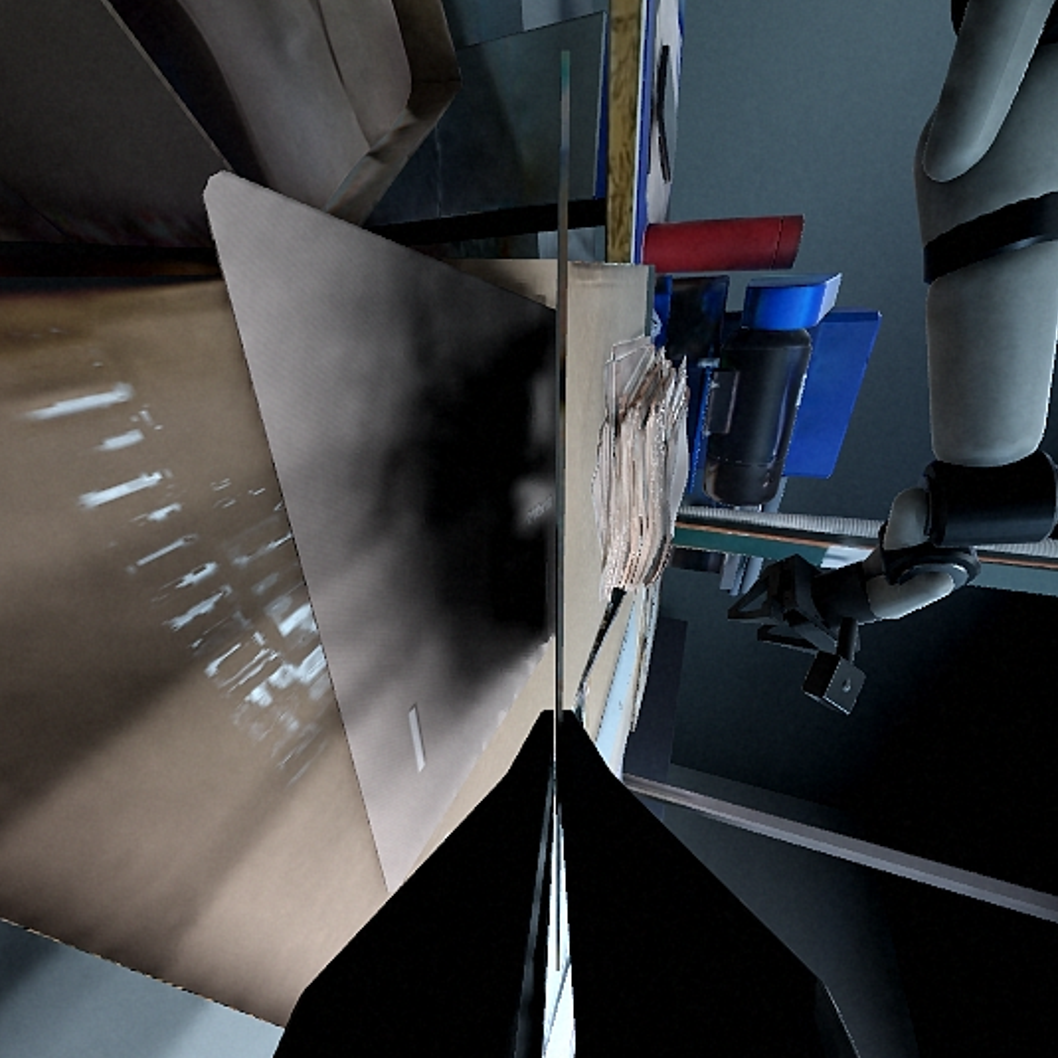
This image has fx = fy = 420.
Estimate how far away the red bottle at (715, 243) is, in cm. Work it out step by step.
Physical size ≈ 22.0 cm
Edges: (642, 246), (800, 241)
Size in pixels = √((800 − 642)² + (246 − 241)²) = 158 px
Depth = focal length × physical size / size in pixels = 420 × 22.0 / 158 = 58.5 cm
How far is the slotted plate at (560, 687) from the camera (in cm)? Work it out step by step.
Physical size ≈ 16.8 cm
Edges: (555, 860), (564, 51)
Size in pixels = √((564 − 555)² + (860 − 51)²) = 809 px
Depth = focal length × physical size / size in pixels = 420 × 16.8 / 809 = 8.7 cm
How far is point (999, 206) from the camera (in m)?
0.23
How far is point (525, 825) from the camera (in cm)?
5.9
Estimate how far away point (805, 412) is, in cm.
81.9
